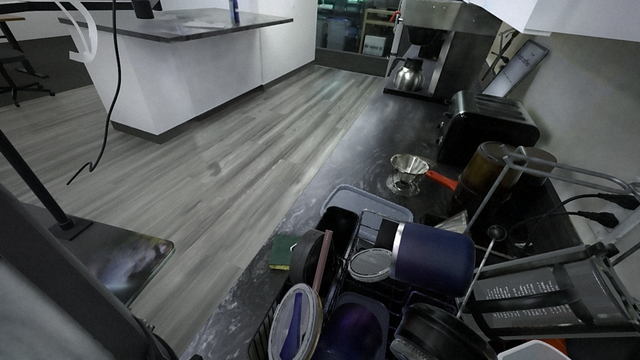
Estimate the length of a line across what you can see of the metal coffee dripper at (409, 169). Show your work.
True size: about 12.9 cm
Edge pixels: (403, 196), (413, 155)
Size in pixels = sqrt((413 - 403)^2 + (196 - 155)^2) = 42 px
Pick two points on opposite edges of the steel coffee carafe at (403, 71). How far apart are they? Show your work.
True size: about 20.1 cm
Edge pixels: (390, 69), (425, 76)
Size in pixels = sqrt((425 - 390)^2 + (76 - 69)^2) = 36 px
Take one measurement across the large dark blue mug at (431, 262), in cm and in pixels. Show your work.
True size: about 8.5 cm
Edge pixels: (426, 288), (440, 228)
Size in pixels = sqrt((440 - 426)^2 + (288 - 228)^2) = 62 px
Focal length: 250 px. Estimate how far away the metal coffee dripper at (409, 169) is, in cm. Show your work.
Distance = focal length * true size / size in pixels = 250 * 12.9 / 42 = 76.8 cm
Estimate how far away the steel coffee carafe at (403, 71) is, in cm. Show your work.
Distance = focal length * true size / size in pixels = 250 * 20.1 / 36 = 139.6 cm
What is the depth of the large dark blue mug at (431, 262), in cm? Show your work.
Distance = focal length * true size / size in pixels = 250 * 8.5 / 62 = 34.3 cm
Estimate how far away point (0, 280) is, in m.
0.079
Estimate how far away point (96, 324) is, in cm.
9.8
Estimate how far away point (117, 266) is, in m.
0.550
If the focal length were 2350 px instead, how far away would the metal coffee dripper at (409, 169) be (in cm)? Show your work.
Distance = focal length * true size / size in pixels = 2350 * 12.9 / 42 = 721.8 cm
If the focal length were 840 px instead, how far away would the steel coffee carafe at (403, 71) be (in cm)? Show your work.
Distance = focal length * true size / size in pixels = 840 * 20.1 / 36 = 469.0 cm
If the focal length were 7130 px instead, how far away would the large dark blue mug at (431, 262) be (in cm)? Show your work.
Distance = focal length * true size / size in pixels = 7130 * 8.5 / 62 = 977.5 cm
